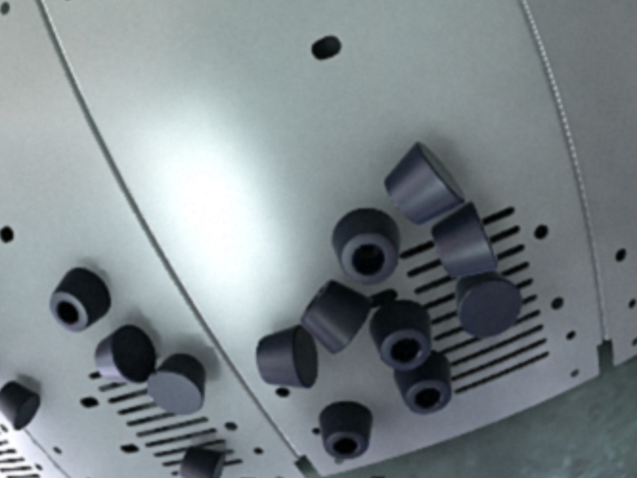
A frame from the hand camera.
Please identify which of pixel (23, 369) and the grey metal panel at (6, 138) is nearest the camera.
the grey metal panel at (6, 138)
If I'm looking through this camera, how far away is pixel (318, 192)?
0.114 meters
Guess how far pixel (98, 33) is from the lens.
0.099 meters
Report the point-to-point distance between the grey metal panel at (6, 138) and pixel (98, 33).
0.045 meters
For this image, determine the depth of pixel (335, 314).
0.109 meters
